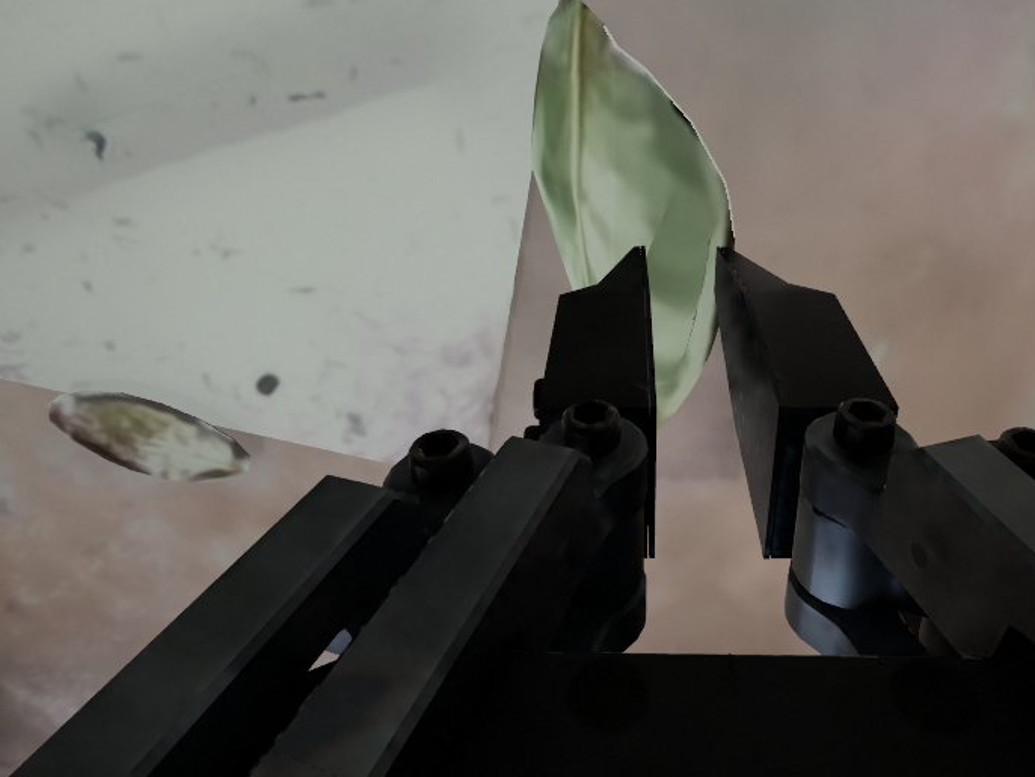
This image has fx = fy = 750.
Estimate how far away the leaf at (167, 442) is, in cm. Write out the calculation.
Physical span ≈ 6.6 cm
Endpoints: (48, 410), (248, 464)
Span in the image = √((248 - 48)² + (464 - 410)²) = 207 px
Depth = focal length × physical span / span in the image = 750 × 6.6 / 207 = 23.9 cm
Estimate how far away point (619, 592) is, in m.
0.07
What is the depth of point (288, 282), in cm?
21.9
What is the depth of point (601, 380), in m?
0.08
